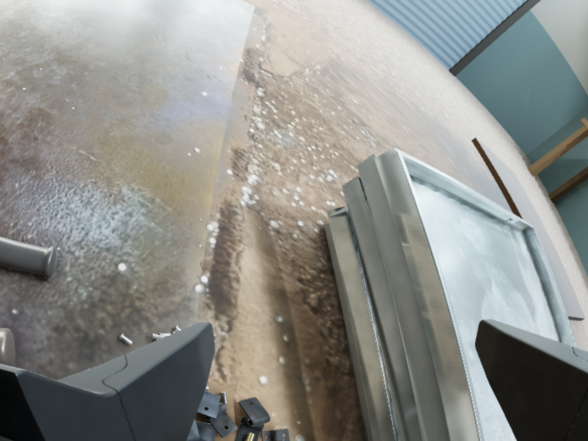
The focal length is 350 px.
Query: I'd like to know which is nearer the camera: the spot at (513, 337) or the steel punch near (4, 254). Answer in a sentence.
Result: Comparing the spot at (513, 337) with the steel punch near (4, 254), the nearer to the camera is the spot at (513, 337).
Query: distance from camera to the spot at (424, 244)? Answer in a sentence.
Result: In this image, the depth of the spot at (424, 244) is roughly 29.5 centimeters.
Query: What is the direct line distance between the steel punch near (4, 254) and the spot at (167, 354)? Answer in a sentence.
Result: The distance of the steel punch near (4, 254) from the spot at (167, 354) is about 24.2 centimeters.
